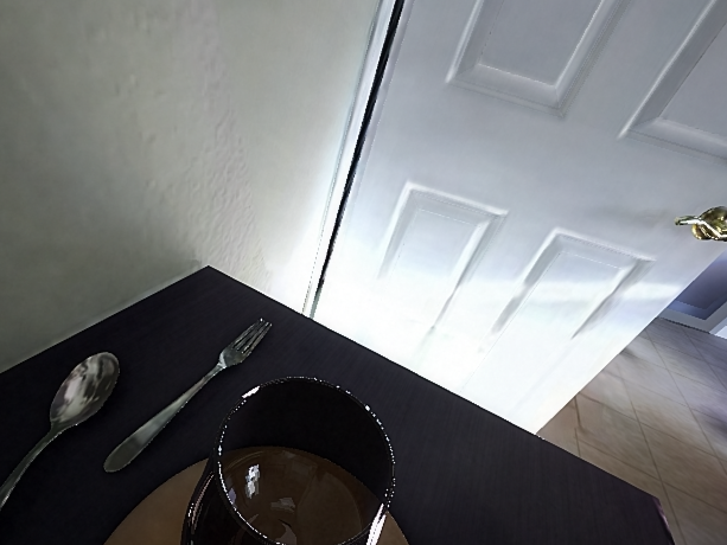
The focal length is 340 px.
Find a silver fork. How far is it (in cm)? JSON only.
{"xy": [142, 441], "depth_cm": 22.9}
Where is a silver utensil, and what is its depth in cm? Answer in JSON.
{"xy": [75, 397], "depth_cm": 24.5}
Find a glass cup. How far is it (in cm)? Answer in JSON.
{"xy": [321, 513], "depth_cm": 20.3}
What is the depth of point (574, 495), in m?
0.28
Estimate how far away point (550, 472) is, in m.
0.29
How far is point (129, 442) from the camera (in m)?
0.23
